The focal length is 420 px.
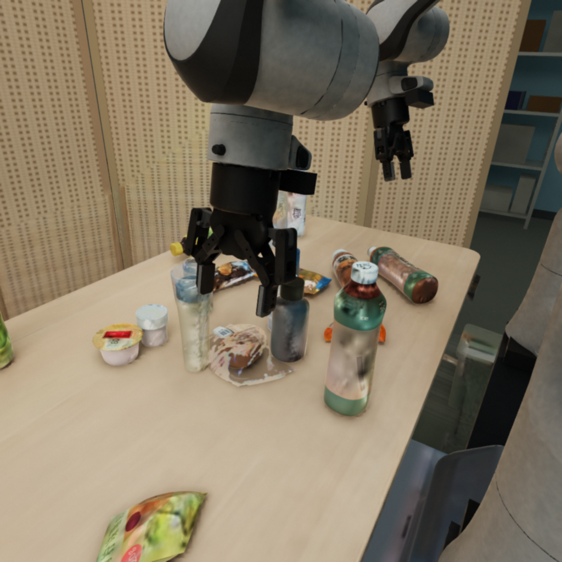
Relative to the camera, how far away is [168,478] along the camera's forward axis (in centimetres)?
48.3

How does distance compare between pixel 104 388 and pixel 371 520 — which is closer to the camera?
pixel 371 520

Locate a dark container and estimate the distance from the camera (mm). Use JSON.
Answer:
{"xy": [284, 318], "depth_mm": 646}

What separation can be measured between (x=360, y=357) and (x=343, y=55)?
1.132 ft

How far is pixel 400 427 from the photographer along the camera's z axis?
568 millimetres

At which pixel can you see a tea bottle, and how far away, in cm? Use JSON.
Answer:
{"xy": [417, 285], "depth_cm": 84.7}

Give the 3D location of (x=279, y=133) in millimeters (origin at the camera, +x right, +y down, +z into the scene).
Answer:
(-2, -147, 420)

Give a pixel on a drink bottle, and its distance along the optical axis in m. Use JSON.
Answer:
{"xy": [346, 359], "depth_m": 0.539}

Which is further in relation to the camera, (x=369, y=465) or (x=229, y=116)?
(x=369, y=465)

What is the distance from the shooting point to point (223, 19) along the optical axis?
267mm

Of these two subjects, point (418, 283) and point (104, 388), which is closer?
point (104, 388)

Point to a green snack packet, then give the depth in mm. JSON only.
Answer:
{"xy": [168, 534], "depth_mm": 399}

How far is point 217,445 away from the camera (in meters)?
0.53

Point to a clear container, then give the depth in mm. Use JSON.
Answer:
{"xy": [191, 336], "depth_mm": 616}

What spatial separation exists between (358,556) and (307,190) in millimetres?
388

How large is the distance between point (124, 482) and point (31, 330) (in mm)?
393

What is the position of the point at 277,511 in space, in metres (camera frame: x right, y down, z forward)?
(-0.004, 0.248, 0.452)

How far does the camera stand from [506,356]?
706 millimetres

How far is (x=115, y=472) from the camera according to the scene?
48.7 centimetres

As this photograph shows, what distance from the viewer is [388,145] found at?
2.881 feet

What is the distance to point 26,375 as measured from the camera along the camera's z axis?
2.067 feet

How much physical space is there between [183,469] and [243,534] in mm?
108

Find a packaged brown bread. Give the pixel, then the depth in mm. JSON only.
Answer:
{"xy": [248, 354], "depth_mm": 642}
